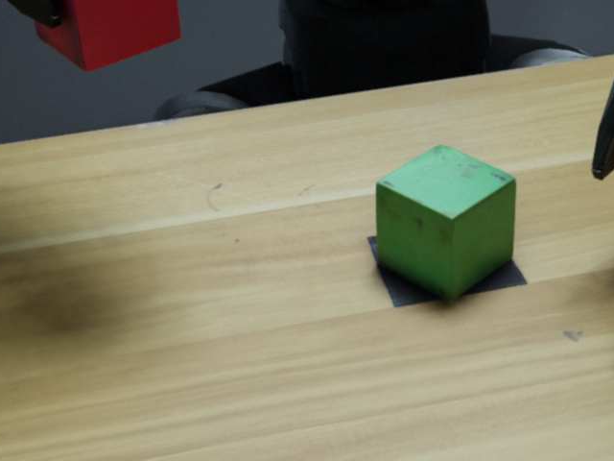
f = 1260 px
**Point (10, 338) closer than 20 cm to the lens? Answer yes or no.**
no

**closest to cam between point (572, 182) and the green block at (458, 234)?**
green block at (458, 234)

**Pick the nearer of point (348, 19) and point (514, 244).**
point (514, 244)

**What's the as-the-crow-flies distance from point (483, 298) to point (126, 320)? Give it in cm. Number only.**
13.9

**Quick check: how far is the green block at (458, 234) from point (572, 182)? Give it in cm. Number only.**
10.3

